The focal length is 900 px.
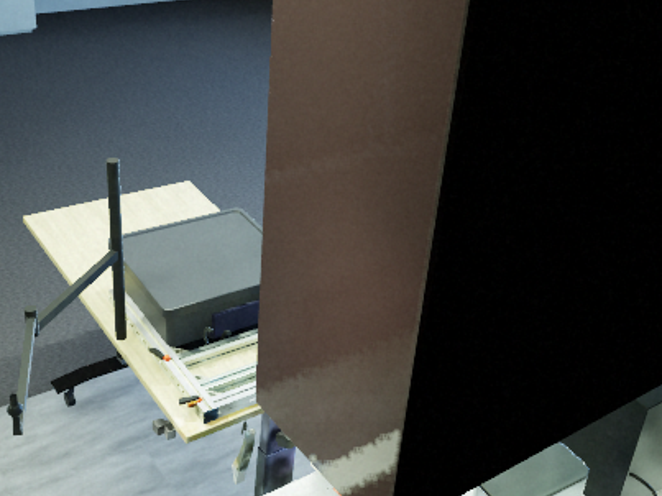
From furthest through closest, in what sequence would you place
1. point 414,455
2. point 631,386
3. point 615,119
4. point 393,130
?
point 631,386, point 414,455, point 615,119, point 393,130

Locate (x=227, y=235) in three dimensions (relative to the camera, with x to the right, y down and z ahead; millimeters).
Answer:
(-319, -39, 2807)

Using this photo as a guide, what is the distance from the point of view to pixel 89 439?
334.7 cm

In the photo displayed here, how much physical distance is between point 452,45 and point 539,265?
352mm

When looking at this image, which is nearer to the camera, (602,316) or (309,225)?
(309,225)

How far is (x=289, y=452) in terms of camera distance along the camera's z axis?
8.615 feet

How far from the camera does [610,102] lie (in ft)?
3.319

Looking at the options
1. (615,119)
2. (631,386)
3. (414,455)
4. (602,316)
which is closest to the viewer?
(615,119)

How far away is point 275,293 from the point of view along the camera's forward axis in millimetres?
1257

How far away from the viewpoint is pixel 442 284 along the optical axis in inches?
38.81

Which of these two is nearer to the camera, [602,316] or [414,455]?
[414,455]

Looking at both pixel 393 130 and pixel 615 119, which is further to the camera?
pixel 615 119

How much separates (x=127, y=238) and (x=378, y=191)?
6.127 ft

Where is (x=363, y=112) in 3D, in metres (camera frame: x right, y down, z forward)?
(0.036, -0.149, 0.982)

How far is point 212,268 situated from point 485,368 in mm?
1620

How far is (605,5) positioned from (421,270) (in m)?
0.340

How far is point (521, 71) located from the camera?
895 mm

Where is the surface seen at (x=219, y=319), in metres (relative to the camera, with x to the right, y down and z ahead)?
(-0.316, 0.202, 2.580)

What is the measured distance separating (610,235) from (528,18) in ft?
1.291

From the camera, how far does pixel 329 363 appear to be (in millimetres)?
1182

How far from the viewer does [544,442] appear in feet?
4.325

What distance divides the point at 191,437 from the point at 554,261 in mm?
1462

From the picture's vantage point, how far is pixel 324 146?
106.4 cm
